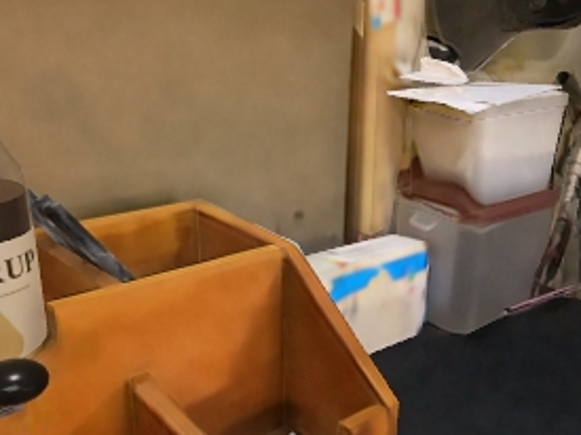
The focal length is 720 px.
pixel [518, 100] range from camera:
696 mm.
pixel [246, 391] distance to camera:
530 mm.
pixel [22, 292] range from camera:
428 mm.
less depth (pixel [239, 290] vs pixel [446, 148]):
Pixel [239, 290].
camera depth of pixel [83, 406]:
453 mm.
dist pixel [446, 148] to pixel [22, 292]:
395 mm.
